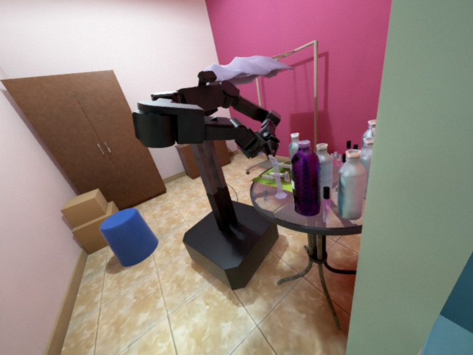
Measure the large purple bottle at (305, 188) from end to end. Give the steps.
Real size ~ 25.9 cm
Edges: (305, 140), (305, 216)
Size in the image = 216 - 140 = 76 px
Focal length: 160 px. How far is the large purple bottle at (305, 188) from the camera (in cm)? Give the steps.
Depth = focal length * real size / size in the image = 160 * 25.9 / 76 = 54.5 cm
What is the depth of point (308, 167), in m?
0.490
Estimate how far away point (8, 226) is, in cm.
107.7
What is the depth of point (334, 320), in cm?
83.2
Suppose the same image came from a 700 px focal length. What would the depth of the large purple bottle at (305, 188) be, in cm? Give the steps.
Depth = focal length * real size / size in the image = 700 * 25.9 / 76 = 238.6 cm
